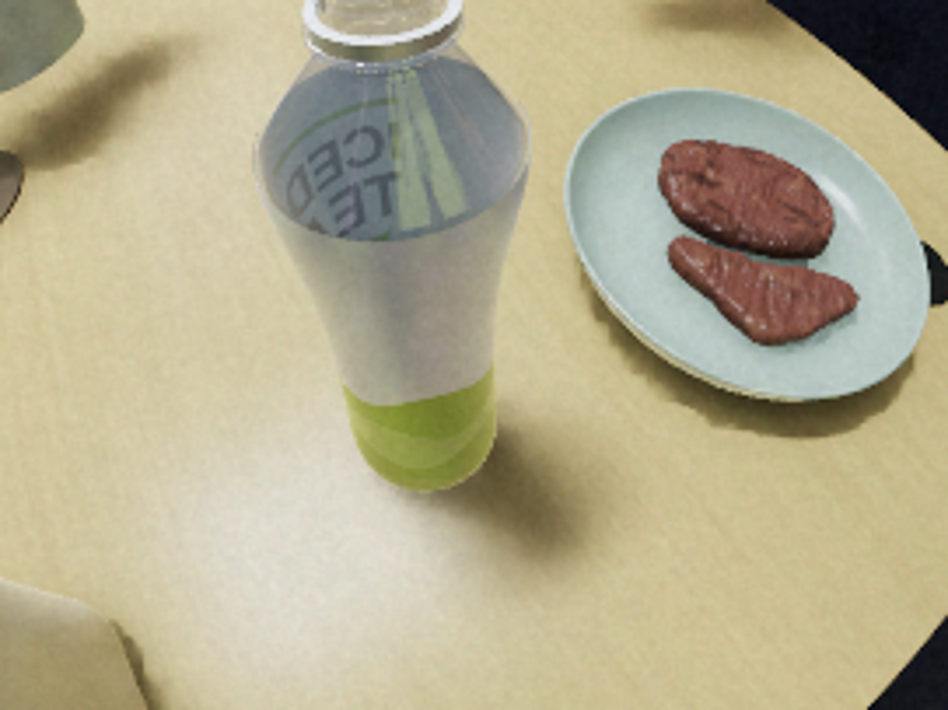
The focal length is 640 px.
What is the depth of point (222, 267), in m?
0.310
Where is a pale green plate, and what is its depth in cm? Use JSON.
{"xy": [883, 239], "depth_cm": 36.3}
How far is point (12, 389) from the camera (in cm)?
25.3
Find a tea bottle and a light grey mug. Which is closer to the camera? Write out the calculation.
Tea bottle: at (400, 176), depth ≈ 11.6 cm
Light grey mug: at (12, 26), depth ≈ 24.7 cm
Compare the depths: 11.6 < 24.7
Answer: tea bottle
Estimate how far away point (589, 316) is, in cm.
32.4
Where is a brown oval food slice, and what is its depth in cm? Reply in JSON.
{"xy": [722, 208], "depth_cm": 35.2}
